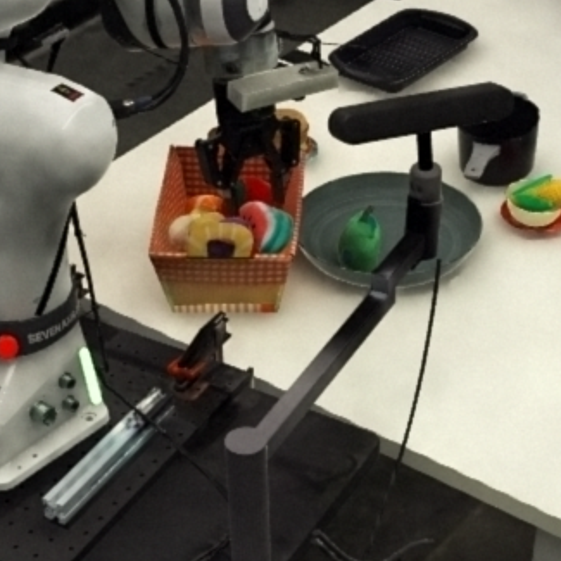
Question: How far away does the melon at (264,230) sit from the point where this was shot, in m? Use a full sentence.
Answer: The picture puts the melon at (264,230) at a depth of 1.85 m.

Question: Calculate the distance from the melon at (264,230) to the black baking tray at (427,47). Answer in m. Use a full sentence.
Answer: Going straight from the melon at (264,230) to the black baking tray at (427,47) covers 0.75 m.

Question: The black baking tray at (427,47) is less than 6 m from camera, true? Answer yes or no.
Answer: Yes.

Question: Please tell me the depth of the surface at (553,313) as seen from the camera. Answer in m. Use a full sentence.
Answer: Seen from the camera, the surface at (553,313) lies at a depth of 1.90 m.

